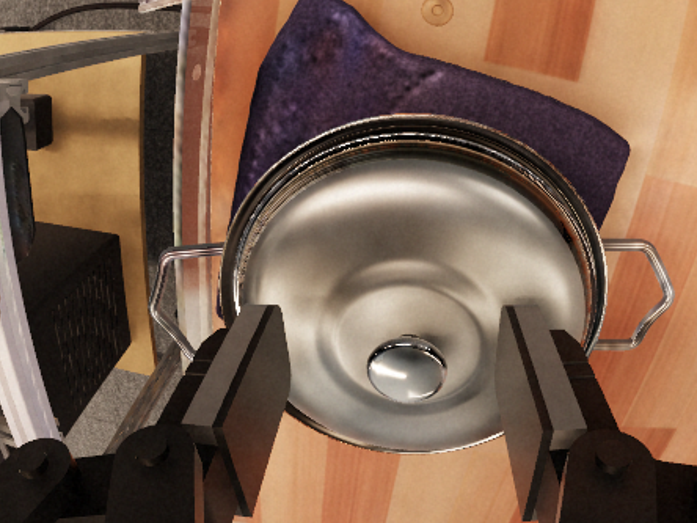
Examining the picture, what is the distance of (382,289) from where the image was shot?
0.360 ft

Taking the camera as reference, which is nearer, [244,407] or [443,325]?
[244,407]

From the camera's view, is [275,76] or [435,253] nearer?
[435,253]

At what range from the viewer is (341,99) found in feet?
0.449

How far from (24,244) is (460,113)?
0.191 meters

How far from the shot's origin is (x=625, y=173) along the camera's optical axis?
0.145 m

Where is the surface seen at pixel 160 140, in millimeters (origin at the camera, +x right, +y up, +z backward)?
(-270, 170, -708)

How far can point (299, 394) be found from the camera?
0.433ft

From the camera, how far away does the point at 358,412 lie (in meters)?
0.130

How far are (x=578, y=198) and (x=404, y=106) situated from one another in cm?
5.3

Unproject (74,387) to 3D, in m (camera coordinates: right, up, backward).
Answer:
(-0.297, -0.132, -0.506)

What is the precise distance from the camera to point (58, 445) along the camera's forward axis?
6.7cm

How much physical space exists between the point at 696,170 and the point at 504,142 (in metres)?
0.085

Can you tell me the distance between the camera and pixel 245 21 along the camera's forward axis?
14.0 cm

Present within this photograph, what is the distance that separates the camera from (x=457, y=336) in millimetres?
112

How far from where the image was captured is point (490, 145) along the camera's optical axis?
0.109 metres

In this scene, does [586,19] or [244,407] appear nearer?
[244,407]

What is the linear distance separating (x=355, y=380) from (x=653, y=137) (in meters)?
0.114

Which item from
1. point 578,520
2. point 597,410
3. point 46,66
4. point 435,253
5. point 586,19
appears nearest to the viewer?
point 578,520

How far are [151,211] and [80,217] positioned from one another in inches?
7.07

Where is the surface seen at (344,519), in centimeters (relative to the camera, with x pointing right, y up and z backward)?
(-0.4, -12.1, -22.9)

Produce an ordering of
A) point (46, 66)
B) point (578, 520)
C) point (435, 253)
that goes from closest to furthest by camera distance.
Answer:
point (578, 520) < point (435, 253) < point (46, 66)
